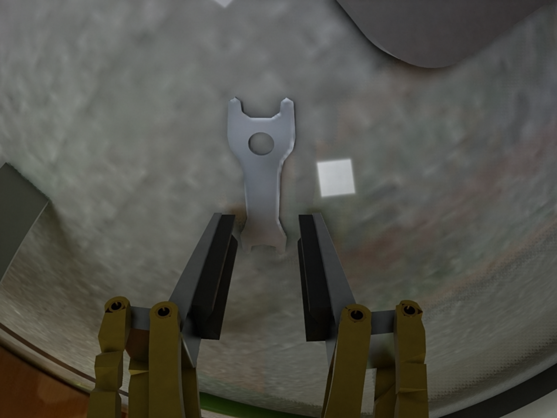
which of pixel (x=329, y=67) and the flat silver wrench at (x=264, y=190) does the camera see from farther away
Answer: the flat silver wrench at (x=264, y=190)
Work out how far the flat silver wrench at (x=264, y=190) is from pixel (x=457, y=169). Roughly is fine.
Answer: 12 cm
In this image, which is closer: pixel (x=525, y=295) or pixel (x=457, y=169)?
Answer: pixel (x=457, y=169)
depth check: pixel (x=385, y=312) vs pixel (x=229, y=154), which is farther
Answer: pixel (x=229, y=154)
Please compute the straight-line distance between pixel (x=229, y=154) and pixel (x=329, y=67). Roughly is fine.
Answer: 7 cm
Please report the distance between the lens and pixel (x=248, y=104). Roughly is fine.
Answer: 13 cm
